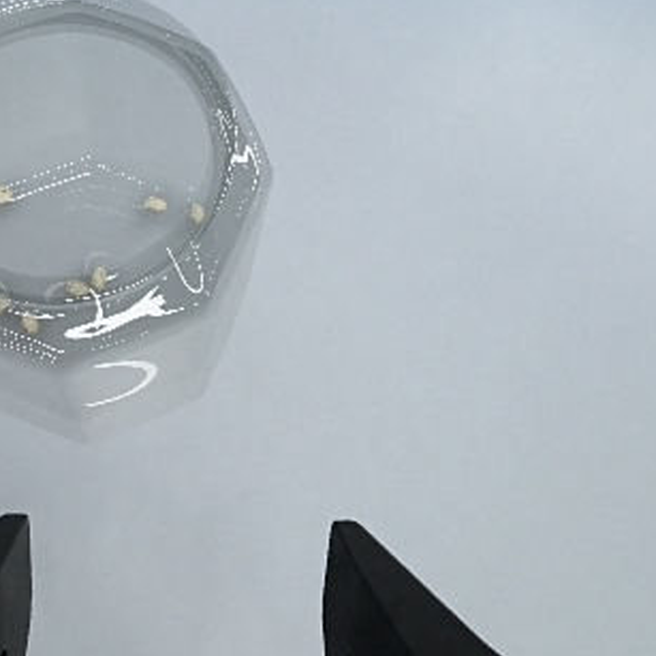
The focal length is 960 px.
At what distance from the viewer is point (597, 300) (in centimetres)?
41.2

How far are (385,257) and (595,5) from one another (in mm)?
166

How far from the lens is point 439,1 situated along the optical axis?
44.3 cm

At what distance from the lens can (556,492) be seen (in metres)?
0.39

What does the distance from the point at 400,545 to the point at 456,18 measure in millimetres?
236

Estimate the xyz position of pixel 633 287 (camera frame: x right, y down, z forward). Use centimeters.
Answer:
(12.6, -1.8, 41.6)

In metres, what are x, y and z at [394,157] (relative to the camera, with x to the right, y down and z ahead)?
(0.028, -0.074, 0.417)

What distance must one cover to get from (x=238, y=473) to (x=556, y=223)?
172mm

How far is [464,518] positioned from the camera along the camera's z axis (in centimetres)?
37.8

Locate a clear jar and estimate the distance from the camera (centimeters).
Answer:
[30, 67], 30.9 centimeters

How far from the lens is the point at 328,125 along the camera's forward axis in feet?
1.37

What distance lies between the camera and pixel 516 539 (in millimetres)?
379

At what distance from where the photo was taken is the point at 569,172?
428mm

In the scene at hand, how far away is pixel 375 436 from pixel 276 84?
0.521ft

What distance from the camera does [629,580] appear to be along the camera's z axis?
382 mm
